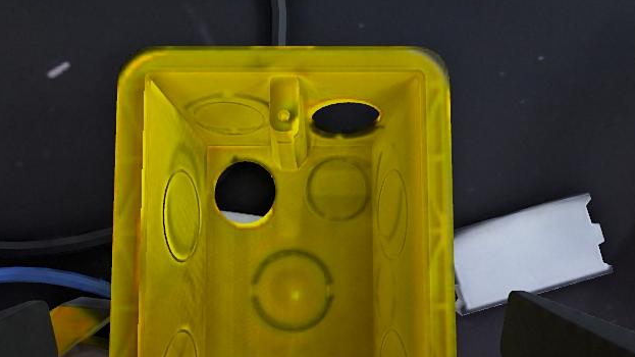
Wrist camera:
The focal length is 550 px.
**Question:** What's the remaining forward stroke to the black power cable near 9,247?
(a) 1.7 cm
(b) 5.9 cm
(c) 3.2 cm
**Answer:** (b)

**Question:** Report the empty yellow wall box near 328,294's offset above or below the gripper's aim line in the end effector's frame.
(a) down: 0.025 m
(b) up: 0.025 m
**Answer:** (a)

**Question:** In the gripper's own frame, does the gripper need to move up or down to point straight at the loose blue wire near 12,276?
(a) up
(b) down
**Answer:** (b)

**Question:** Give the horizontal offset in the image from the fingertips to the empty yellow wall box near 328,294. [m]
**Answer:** right: 0.012 m

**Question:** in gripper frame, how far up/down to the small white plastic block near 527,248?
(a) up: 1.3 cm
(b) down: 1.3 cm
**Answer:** (b)

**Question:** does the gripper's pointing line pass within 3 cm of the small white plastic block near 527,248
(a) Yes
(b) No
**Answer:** (b)

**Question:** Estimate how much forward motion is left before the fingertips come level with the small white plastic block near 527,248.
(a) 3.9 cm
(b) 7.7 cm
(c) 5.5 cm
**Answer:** (c)

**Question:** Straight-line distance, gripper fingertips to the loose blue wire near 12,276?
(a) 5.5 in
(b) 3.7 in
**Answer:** (b)

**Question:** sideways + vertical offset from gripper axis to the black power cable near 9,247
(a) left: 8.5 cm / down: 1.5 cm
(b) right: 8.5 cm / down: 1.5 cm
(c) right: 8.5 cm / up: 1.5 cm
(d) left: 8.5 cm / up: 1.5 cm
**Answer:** (a)

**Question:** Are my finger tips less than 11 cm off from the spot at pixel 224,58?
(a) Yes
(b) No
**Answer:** (a)

